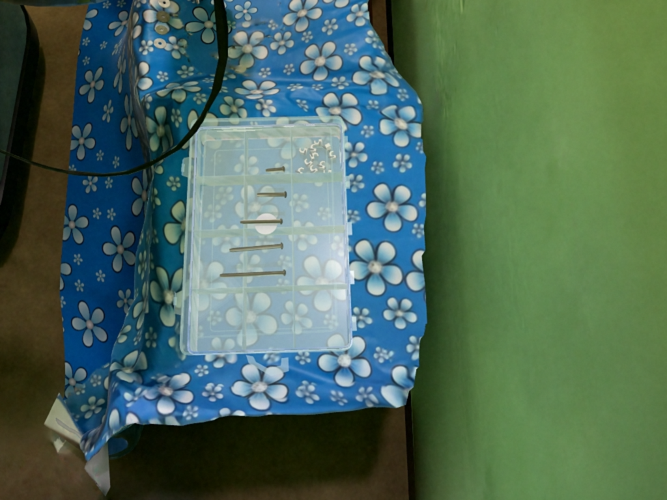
Seen from the camera, the clear plastic compartment box at [303, 294] lies at a depth of 635 mm.
The camera is separated from the spot at pixel [220, 52] by 466 mm.
Subtracting the depth of the spot at pixel [215, 75] from that of the spot at pixel [4, 215] gives 403 mm.
The image puts the spot at pixel [33, 65] at a depth of 967 mm.
The range from the camera to the spot at pixel [23, 38] is 932 mm.
Seen from the camera, the spot at pixel [12, 66] lies at a depth of 896 mm.
The image puts the spot at pixel [10, 67] at a depth of 892 mm.
